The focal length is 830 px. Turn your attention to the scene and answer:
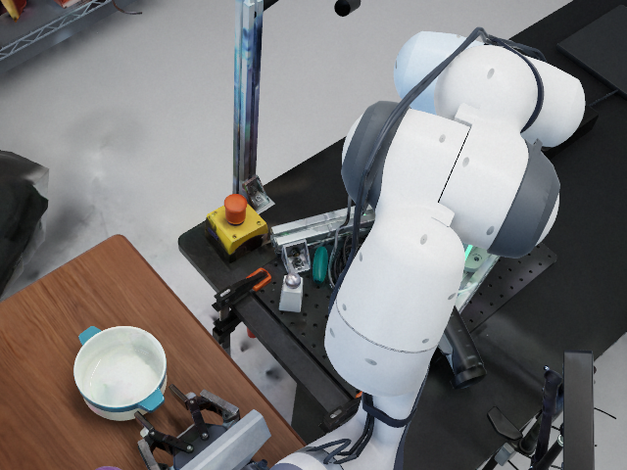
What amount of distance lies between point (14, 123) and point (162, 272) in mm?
699

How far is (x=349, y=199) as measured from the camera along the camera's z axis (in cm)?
137.7

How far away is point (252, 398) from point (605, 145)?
2.882 feet

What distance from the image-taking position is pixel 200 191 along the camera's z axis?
2363 millimetres

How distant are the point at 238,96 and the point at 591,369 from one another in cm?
66.6

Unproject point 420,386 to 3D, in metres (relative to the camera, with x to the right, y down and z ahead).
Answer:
(0.117, 0.166, 0.904)

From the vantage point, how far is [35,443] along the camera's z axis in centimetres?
113.2

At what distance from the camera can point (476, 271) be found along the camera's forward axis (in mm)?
1344

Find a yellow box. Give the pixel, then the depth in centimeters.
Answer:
[232,237], 134.0 centimeters

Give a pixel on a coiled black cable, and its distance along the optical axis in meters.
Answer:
[336,274], 1.341 meters

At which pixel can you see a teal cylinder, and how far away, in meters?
[317, 268], 1.343 meters

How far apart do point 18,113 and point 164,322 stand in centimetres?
148.1

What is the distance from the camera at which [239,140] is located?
1380mm

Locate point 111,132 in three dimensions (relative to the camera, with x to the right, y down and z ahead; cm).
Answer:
(-60.4, -30.6, 246.3)

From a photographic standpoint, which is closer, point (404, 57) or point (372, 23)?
point (404, 57)

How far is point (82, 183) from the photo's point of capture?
2.347 metres

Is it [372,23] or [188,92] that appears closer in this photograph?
[188,92]

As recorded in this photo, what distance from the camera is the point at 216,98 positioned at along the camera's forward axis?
257.5 cm

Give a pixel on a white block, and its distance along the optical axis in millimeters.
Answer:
(290, 293), 1277 millimeters

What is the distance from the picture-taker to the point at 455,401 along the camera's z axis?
4.147 ft

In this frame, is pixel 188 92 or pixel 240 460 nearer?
pixel 240 460
